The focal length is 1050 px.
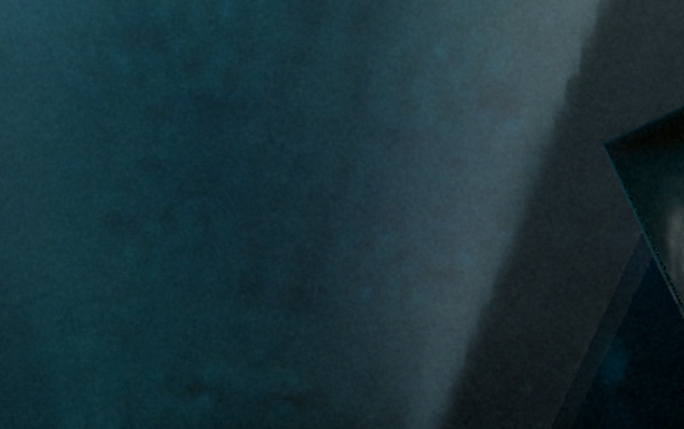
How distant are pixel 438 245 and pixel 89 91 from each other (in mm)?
38

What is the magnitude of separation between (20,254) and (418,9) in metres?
0.047

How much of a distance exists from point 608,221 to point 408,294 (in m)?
0.021

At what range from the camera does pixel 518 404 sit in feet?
0.395

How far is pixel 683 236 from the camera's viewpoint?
0.087 metres

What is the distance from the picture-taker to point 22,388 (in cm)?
11.6

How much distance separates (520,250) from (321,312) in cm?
2.2

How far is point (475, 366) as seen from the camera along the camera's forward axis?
0.117m

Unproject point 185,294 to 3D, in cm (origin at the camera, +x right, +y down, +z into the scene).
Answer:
(-1.6, 0.8, 11.0)

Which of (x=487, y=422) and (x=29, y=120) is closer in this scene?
(x=29, y=120)

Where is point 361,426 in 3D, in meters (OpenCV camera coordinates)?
(0.002, 0.024, 0.121)

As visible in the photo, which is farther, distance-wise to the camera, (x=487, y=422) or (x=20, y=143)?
(x=487, y=422)

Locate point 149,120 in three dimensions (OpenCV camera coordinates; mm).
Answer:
(-18, -9, 99)

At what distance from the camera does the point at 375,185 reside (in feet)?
0.340

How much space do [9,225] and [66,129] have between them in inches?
0.51

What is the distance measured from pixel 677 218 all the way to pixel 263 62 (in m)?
0.038

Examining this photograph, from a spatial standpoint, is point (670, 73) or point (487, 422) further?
point (487, 422)

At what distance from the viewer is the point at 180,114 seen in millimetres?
98

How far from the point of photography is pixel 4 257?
0.106m

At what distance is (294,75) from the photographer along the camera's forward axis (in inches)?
3.81

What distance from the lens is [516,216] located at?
4.19 inches
